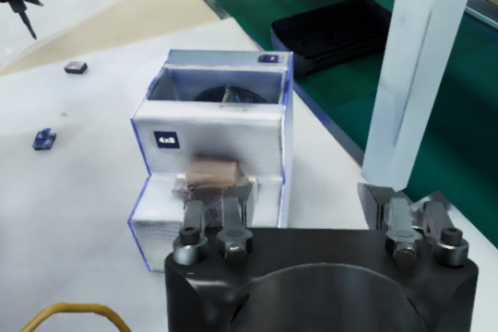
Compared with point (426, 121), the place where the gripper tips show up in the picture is lower.
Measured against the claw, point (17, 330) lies left.
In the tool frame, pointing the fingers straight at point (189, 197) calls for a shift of 9.2cm to the left and 3.6cm down.
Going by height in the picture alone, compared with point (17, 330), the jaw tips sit higher.
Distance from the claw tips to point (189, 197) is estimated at 13.1cm.
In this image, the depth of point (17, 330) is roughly 36.1cm.
